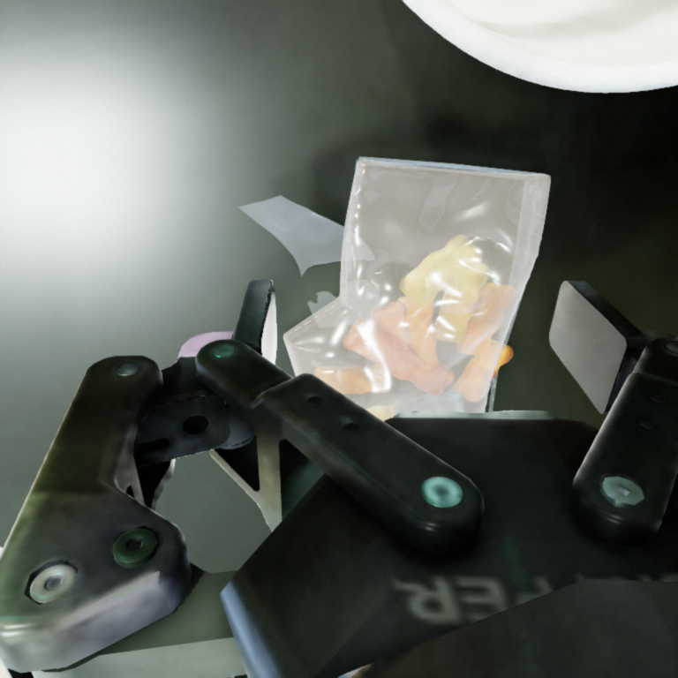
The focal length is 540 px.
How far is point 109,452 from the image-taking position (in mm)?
85

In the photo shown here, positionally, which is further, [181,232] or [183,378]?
[181,232]

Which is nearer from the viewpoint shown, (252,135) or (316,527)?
(316,527)

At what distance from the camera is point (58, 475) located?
3.18 inches

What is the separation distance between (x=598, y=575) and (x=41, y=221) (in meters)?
0.194

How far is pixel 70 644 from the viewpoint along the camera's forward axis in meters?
0.064

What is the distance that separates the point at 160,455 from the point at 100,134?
0.384ft

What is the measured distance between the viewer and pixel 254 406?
9.6 centimetres

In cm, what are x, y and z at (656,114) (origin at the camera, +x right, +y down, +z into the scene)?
(10.8, -7.6, 18.2)

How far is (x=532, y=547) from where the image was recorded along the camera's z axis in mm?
74

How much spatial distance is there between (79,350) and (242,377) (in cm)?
13.9

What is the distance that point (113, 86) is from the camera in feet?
0.550

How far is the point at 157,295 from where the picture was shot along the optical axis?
0.204m

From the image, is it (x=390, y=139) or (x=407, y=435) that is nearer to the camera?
(x=407, y=435)

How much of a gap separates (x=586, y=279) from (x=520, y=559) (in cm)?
16.7

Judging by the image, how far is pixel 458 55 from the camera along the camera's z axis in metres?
0.169

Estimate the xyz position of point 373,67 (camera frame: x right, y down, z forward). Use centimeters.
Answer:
(1.1, -8.6, 16.9)
